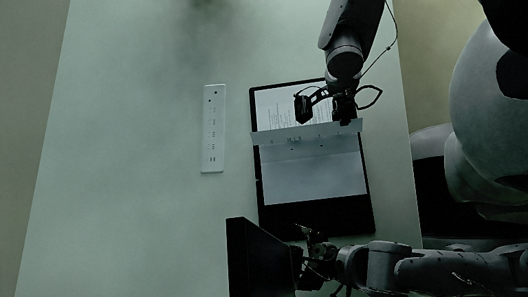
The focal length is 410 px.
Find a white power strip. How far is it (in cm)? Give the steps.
Position in the image: (217, 101)
Endpoints: (211, 173), (215, 84)
Size in pixels = sqrt((215 - 211)^2 + (173 - 84)^2) = 89 px
Physical size ≈ 29.8 cm
Distance from the camera = focal length * physical size / size in pixels = 410 * 29.8 / 89 = 137.3 cm
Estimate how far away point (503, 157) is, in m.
0.607
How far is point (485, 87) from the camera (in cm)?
62.2
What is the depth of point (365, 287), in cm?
77.0
